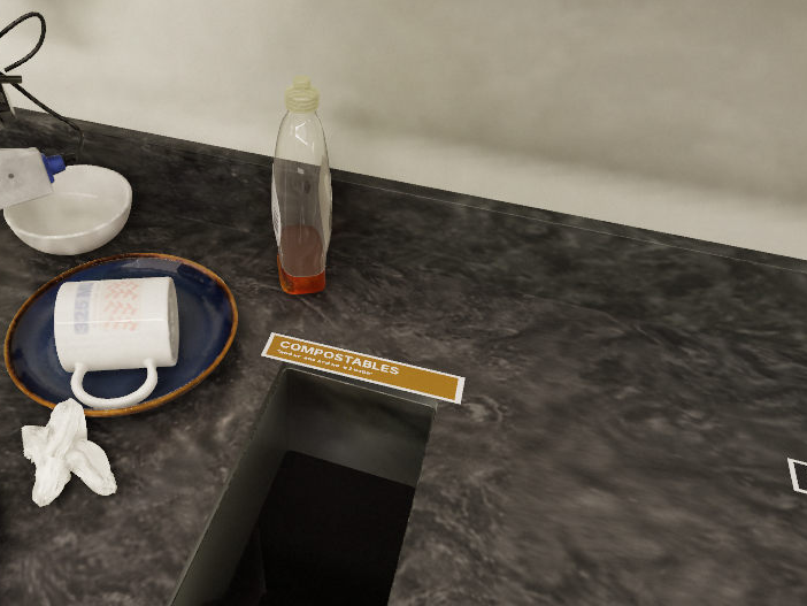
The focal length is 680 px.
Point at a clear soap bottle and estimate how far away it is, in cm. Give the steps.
Pixel: (296, 242)
Opposite edges: (271, 202), (331, 202)
Span in the image = 331 - 271 = 60 px
Physical span: about 6.0 cm
Distance from the camera = focal length * physical span / span in the image = 680 * 6.0 / 60 = 68.0 cm
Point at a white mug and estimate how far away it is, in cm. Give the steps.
Pixel: (147, 320)
Opposite edges: (56, 347), (179, 340)
Span in the image = sqrt((179 - 56)^2 + (347 - 340)^2) = 123 px
Physical span: about 11.3 cm
Distance from the camera = focal length * physical span / span in the image = 680 * 11.3 / 123 = 62.5 cm
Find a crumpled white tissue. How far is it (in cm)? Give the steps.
Pixel: (66, 434)
Opposite edges: (27, 458), (97, 445)
Span in the image = sqrt((97 - 27)^2 + (458 - 445)^2) = 71 px
Physical span: about 5.7 cm
Distance from the camera = focal length * physical span / span in the image = 680 * 5.7 / 71 = 54.6 cm
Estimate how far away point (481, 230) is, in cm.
69.2
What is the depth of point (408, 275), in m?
0.75
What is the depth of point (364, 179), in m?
0.71
